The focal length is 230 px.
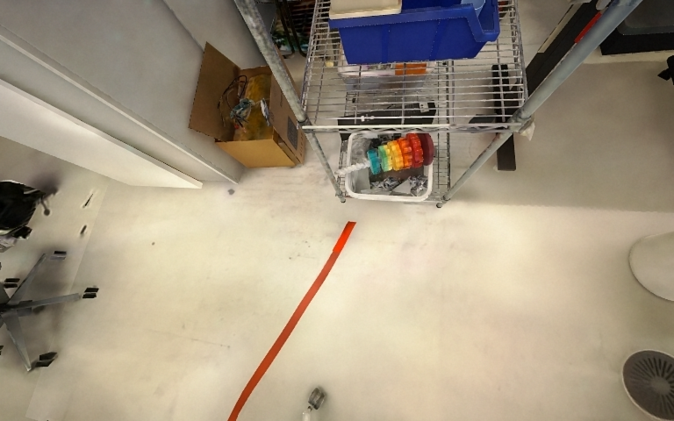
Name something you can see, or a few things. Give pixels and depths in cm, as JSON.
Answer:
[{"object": "blue plastic bin", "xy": [451, 24], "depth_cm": 48.9}, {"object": "stacking gear", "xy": [406, 161], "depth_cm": 93.3}, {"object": "brown cardboard box", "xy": [244, 124], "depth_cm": 120.1}]

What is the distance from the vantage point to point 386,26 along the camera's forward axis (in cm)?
50.2

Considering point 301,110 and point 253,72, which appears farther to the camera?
point 253,72

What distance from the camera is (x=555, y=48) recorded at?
810mm

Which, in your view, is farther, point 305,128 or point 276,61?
point 305,128

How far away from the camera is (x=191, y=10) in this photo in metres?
1.003

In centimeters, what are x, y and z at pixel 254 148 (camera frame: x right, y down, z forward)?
(-42.1, -31.8, 119.6)

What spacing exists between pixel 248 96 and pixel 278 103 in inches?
11.84

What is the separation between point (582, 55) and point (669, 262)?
1.061m

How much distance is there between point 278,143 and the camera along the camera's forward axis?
1.155 meters

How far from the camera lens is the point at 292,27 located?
1.303 metres

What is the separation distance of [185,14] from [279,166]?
75.6 cm

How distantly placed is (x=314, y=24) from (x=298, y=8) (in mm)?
1069

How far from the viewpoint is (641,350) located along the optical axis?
91.9 cm

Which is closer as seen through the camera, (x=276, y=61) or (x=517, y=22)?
(x=276, y=61)

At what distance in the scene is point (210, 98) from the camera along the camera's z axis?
108.8 cm

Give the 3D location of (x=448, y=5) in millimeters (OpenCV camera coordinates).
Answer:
(267, -489, 556)

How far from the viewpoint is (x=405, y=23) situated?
494 mm
